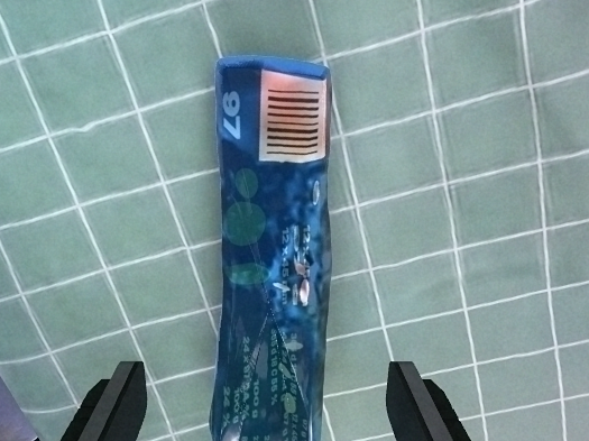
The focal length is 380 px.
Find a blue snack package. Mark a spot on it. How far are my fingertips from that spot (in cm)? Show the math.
Where the fingertips would meet: pixel (266, 371), depth ≈ 13.5 cm
Blue snack package: pixel (267, 231), depth ≈ 16.4 cm
Ahead = object depth - fingertip depth = 16.4 - 13.5 = 2.9 cm
Right of the fingertips ≈ 0.0 cm
Down from the fingertips ≈ -4.6 cm
Distance = √(ahead² + right² + down²) = √(2.9² + 0.0² + (-4.6)²) = 5.4 cm
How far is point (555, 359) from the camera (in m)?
0.226
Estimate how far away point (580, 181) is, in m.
0.195
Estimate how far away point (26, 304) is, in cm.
20.9
